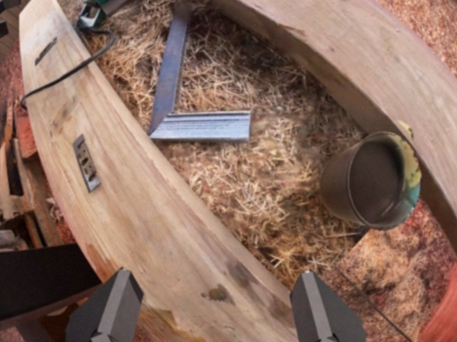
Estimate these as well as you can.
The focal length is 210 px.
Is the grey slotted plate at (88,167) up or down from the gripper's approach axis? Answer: Shift down.
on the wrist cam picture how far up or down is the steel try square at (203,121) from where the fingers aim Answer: I'd say 1.9 cm up.
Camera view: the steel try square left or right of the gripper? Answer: It's left for the steel try square.
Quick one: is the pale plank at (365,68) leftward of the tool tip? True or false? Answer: false
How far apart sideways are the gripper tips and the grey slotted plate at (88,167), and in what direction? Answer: 17.3 cm left or so.
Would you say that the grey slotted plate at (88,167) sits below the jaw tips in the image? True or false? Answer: False.
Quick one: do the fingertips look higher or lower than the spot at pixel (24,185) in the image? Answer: In the image, the fingertips appear lower than the spot at pixel (24,185).
